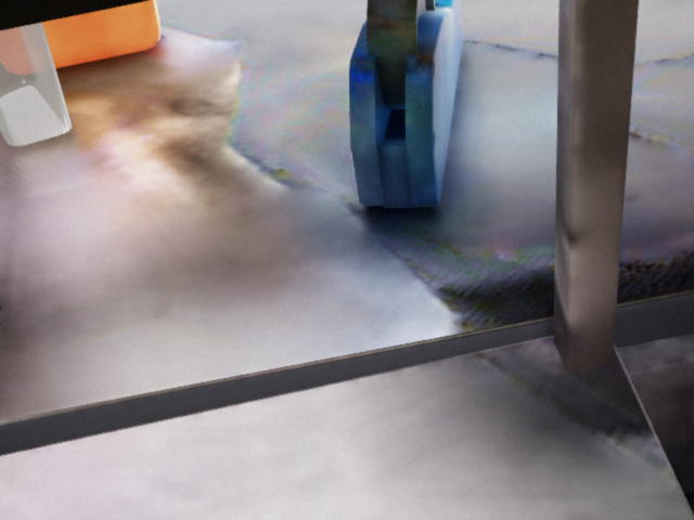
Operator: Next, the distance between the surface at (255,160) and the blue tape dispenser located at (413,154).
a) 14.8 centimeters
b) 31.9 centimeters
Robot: a)
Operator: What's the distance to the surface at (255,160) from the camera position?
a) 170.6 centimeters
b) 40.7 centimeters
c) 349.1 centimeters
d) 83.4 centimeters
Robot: d)
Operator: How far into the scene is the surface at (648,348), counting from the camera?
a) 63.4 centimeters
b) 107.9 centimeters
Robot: b)
